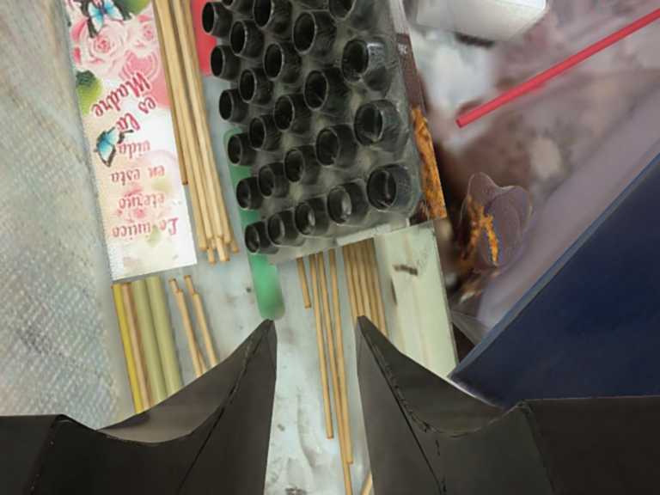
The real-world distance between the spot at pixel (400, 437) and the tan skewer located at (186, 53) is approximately 209 millimetres.
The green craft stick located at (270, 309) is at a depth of 231 millimetres.
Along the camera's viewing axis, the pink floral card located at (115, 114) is 232 millimetres out.
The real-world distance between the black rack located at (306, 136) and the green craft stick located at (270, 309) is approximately 89 millimetres.
